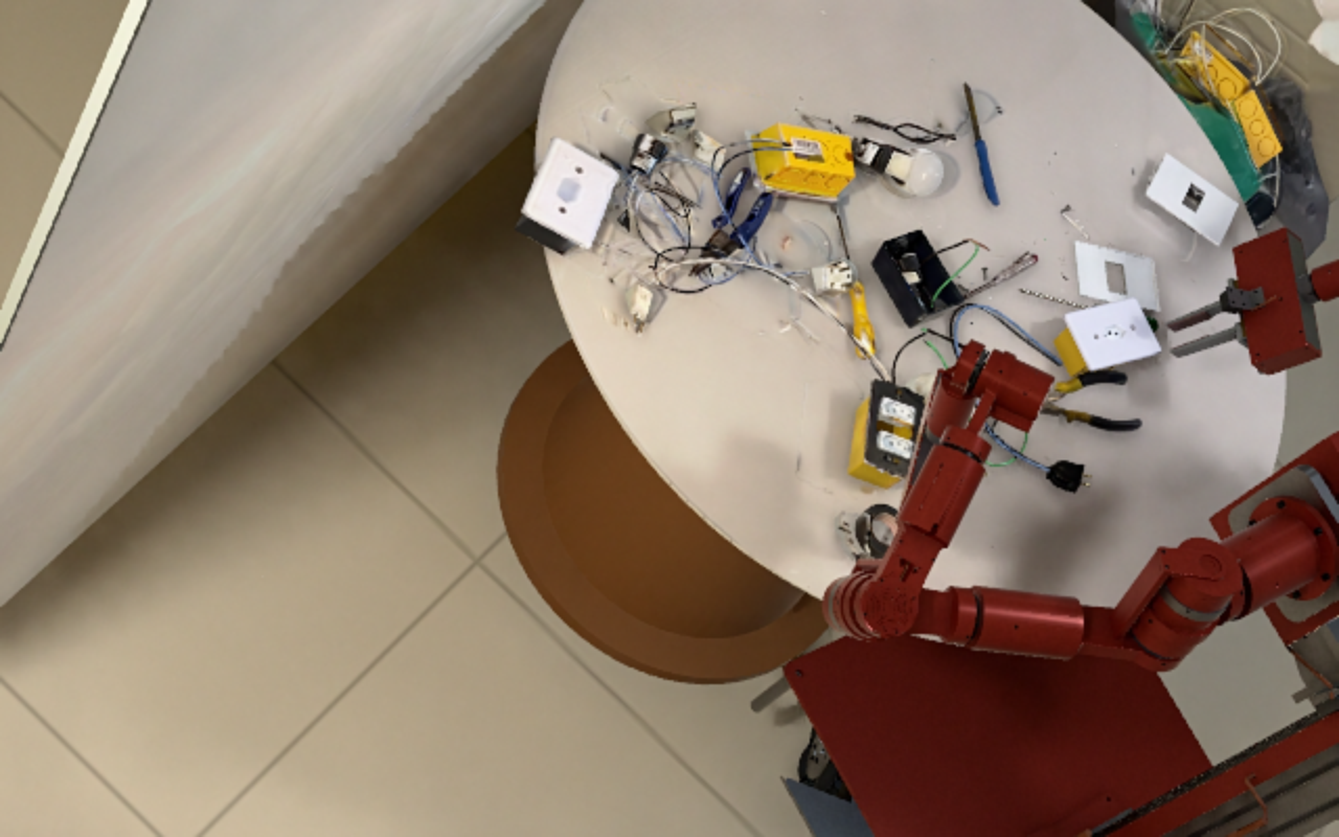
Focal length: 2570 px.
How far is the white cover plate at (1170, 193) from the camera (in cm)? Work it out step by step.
Real span ≈ 12.2 cm
Edges: (1155, 173), (1229, 225)
Apparent span = √((1229 − 1155)² + (225 − 173)²) = 90 px
Depth = focal length × real span ÷ apparent span = 2570 × 12.2 ÷ 90 = 348.4 cm
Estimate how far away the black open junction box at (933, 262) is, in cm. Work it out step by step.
Real span ≈ 10.7 cm
Edges: (914, 230), (958, 305)
Apparent span = √((958 − 914)² + (305 − 230)²) = 87 px
Depth = focal length × real span ÷ apparent span = 2570 × 10.7 ÷ 87 = 316.1 cm
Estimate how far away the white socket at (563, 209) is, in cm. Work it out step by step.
Real span ≈ 11.8 cm
Edges: (548, 247), (586, 155)
Apparent span = √((586 − 548)² + (247 − 155)²) = 100 px
Depth = focal length × real span ÷ apparent span = 2570 × 11.8 ÷ 100 = 303.3 cm
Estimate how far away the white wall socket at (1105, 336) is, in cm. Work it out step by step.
Real span ≈ 12.2 cm
Edges: (1056, 349), (1149, 326)
Apparent span = √((1149 − 1056)² + (349 − 326)²) = 96 px
Depth = focal length × real span ÷ apparent span = 2570 × 12.2 ÷ 96 = 326.6 cm
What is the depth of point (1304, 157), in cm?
396.0
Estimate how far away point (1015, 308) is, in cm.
322.3
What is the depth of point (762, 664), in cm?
373.8
